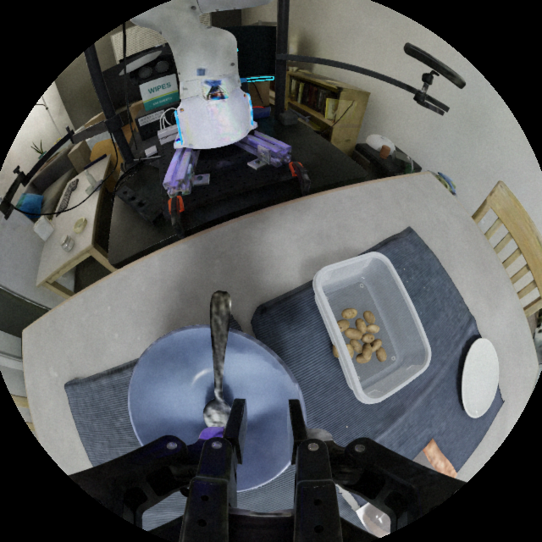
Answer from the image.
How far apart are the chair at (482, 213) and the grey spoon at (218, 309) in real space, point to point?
The Euclidean distance from the chair at (482, 213) to the grey spoon at (218, 309) measures 76.3cm.
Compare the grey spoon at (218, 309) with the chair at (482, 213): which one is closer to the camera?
Comparing the grey spoon at (218, 309) and the chair at (482, 213), the smaller distance from the camera belongs to the grey spoon.
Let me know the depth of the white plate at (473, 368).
From the lens, the white plate at (473, 368) is about 17.3cm away.
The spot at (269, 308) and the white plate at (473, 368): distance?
As the crow flies, the spot at (269, 308) to the white plate at (473, 368) is 35.8cm.
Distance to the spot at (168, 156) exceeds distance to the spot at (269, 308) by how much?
The depth gap between the spot at (269, 308) and the farther spot at (168, 156) is 19.0cm.
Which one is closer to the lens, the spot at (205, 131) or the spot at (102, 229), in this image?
Between the spot at (205, 131) and the spot at (102, 229), the one that comes first in depth is the spot at (205, 131).
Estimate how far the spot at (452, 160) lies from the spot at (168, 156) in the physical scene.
Measured point to point, the spot at (168, 156) and the spot at (452, 160) are 154.8cm apart.
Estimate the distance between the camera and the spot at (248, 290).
The spot at (248, 290) has a depth from the camera of 24.7cm.
